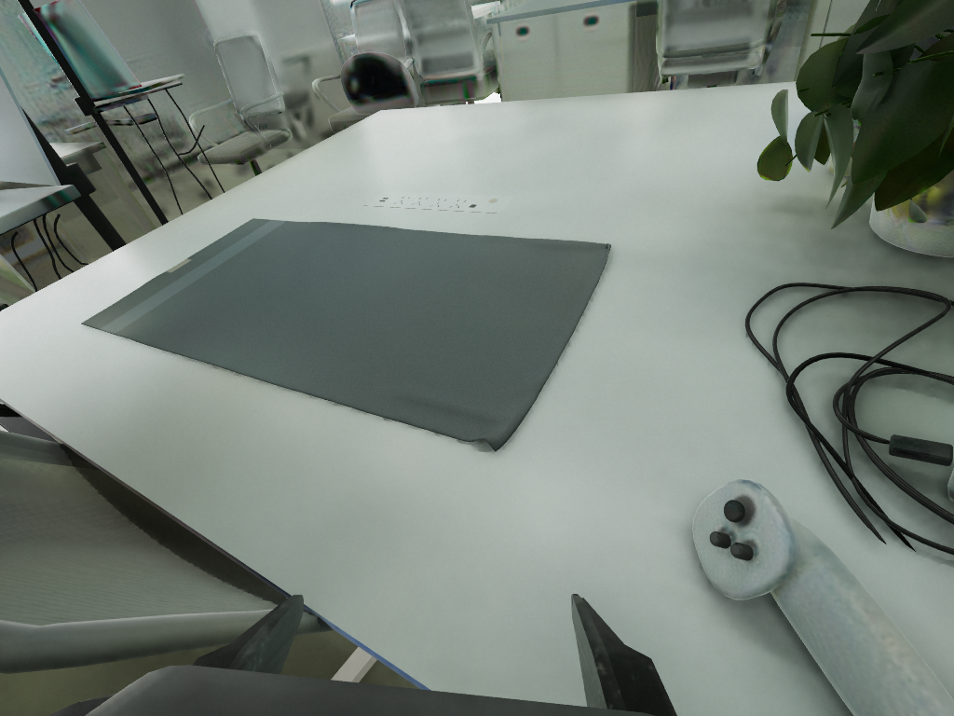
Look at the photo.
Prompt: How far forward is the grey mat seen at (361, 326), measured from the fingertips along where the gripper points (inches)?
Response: I'd say 16.0 inches.

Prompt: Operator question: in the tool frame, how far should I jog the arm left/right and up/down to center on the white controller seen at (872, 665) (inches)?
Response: The sideways and vertical offset from the gripper's axis to the white controller seen at (872, 665) is 7.5 inches to the right and 2.5 inches down.

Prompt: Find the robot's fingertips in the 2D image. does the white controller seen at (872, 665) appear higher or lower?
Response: The white controller seen at (872, 665) is lower in the 2D image.

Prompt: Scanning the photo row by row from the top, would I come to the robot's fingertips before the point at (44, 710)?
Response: Yes.

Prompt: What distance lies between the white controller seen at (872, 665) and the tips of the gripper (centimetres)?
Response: Around 20.3 centimetres to the white controller seen at (872, 665).

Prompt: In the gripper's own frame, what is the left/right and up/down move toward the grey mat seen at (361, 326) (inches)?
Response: To center the grey mat seen at (361, 326) on the tool axis, the gripper moves 4.9 inches to the left and 2.5 inches up.

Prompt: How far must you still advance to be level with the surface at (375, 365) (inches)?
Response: 13.4 inches along the approach axis.

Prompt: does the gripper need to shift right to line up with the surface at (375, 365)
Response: No

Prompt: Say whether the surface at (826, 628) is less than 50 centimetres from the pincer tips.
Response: Yes

